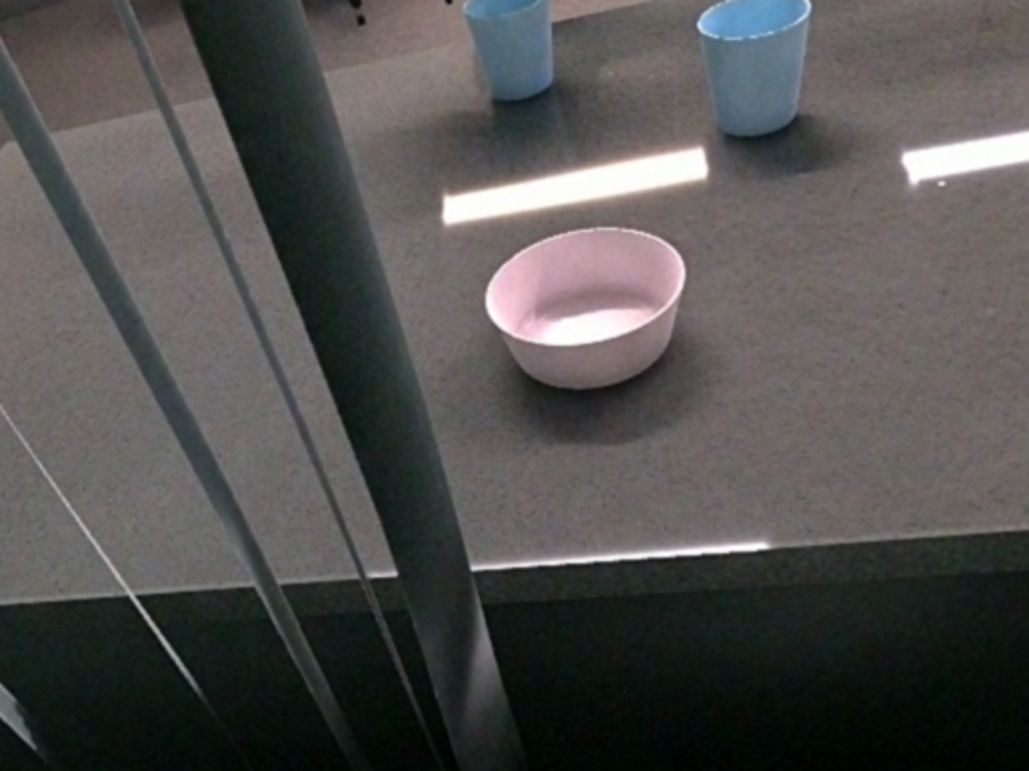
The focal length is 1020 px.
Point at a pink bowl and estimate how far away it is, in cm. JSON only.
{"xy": [602, 308], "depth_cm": 68.0}
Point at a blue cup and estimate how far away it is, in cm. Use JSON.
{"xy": [764, 76], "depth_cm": 75.2}
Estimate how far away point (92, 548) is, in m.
0.65
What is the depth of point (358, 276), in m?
0.36
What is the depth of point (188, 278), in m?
0.87
